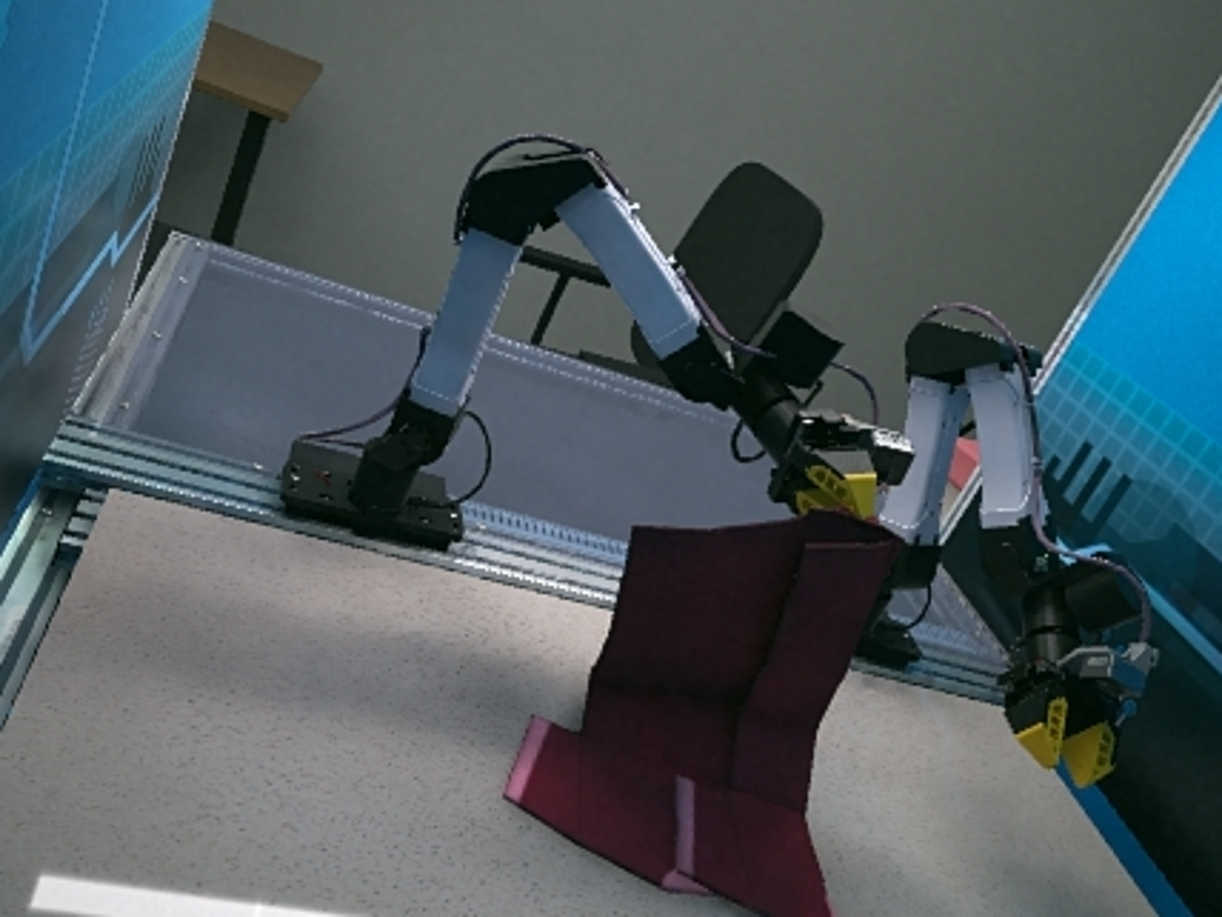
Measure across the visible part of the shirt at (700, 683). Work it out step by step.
True size ≈ 29.8 cm
Edges: (665, 891), (728, 525)
Size in pixels = √((728 - 665)² + (891 - 525)²) = 371 px
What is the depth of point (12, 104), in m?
0.529
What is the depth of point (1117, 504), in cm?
142.5
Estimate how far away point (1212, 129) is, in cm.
146.8
